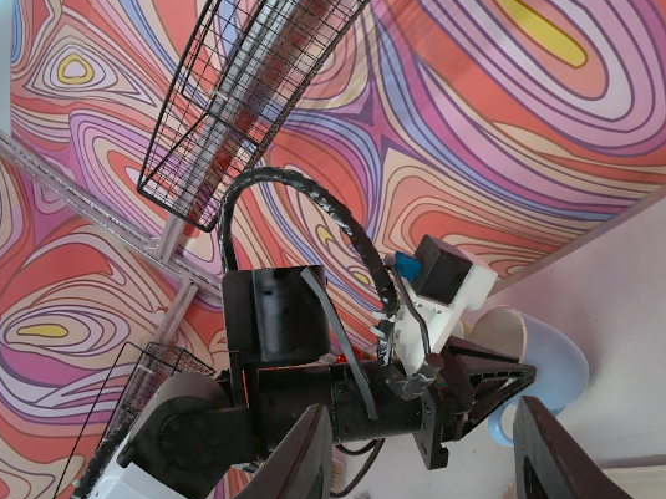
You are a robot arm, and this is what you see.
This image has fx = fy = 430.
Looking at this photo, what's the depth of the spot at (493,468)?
About 15.6 inches.

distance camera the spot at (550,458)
I'd estimate 2.5 inches.

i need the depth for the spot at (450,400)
Roughly 9.2 inches.

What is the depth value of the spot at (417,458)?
Looks like 20.4 inches.

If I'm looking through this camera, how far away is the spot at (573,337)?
Approximately 15.8 inches.

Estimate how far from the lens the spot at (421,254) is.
Around 10.1 inches.

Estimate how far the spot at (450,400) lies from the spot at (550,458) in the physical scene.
Estimated: 7.1 inches.

